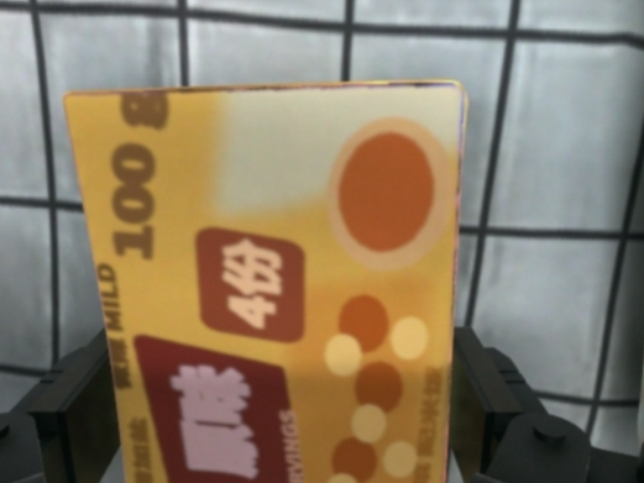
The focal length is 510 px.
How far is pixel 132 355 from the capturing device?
4.16 inches

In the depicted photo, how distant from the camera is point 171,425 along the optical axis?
110 millimetres

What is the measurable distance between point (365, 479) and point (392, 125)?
0.250ft

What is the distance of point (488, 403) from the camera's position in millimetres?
91

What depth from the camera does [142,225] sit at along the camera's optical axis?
0.320ft

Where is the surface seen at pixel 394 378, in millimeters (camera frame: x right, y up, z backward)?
(15, -28, -106)

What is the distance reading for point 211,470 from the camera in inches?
4.43

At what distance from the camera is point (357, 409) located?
0.108 metres

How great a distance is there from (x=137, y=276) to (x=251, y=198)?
28 millimetres

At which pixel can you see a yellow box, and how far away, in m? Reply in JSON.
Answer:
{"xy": [308, 379], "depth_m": 0.106}

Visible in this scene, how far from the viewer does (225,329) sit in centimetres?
10.3

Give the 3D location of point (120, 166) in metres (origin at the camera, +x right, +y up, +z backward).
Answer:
(-0.037, 0.014, -0.094)

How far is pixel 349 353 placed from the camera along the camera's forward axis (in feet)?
0.342

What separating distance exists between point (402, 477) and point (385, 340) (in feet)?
0.111
